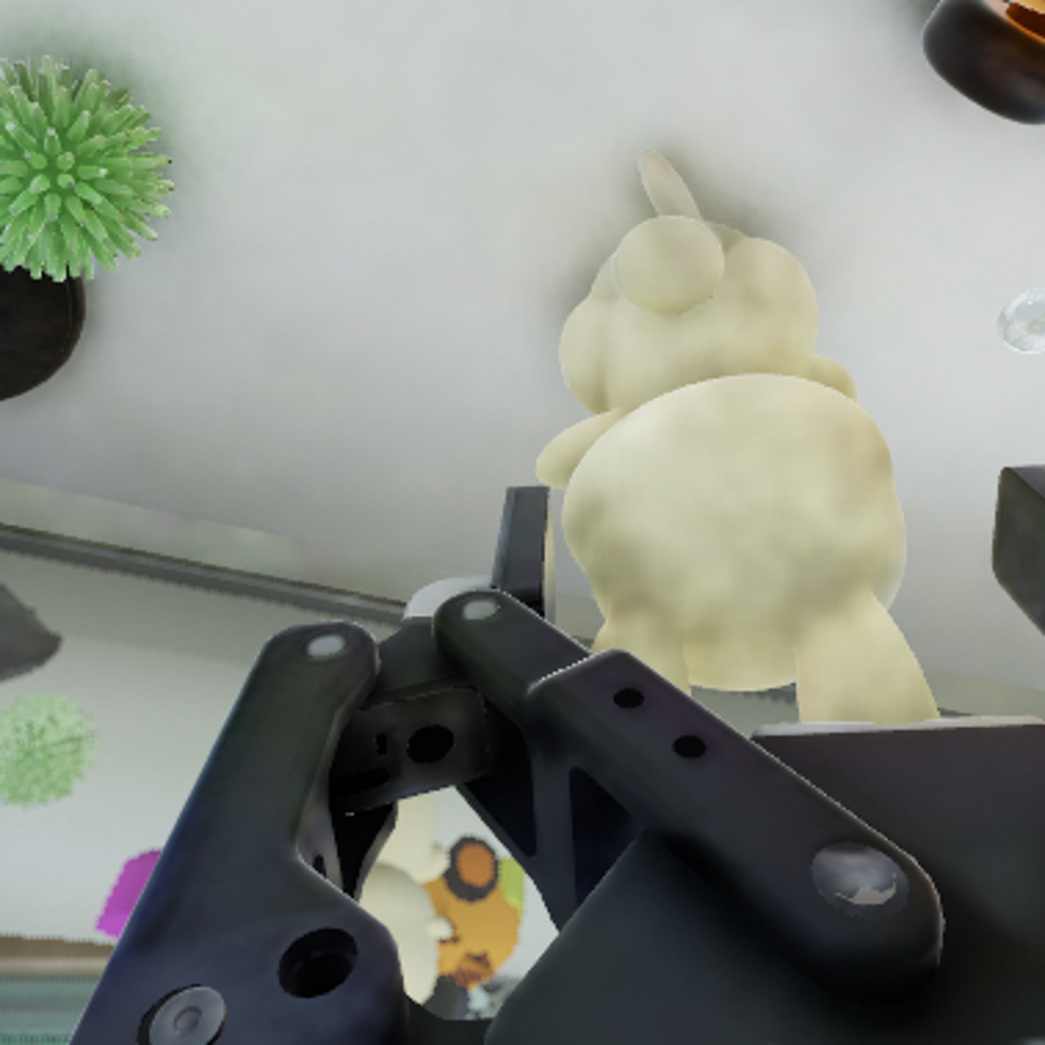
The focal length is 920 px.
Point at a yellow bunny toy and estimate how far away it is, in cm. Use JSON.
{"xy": [792, 529], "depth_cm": 14.2}
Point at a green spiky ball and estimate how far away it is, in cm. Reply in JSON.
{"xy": [42, 161], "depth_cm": 15.6}
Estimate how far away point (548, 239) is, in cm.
20.8
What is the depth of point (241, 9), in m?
0.17
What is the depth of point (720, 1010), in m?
0.07
